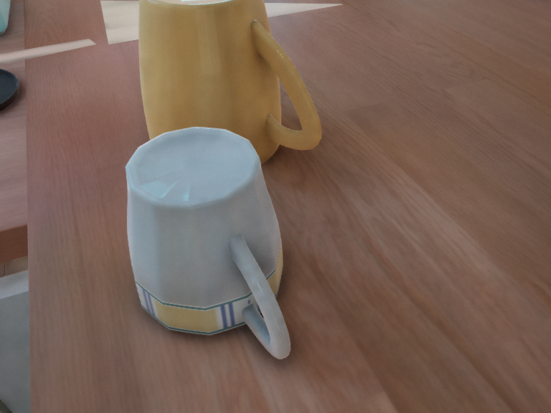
The estimated depth of the surface at (130, 366) from the camera is 221 mm.
The surface at (368, 193) sits 314 mm from the camera.
From the lens, the surface at (2, 168) is about 340 mm away.
The 3D distance between the surface at (186, 114) and the surface at (171, 196) comes to 118 mm.
Looking through the camera, the surface at (507, 226) is about 290 mm away.
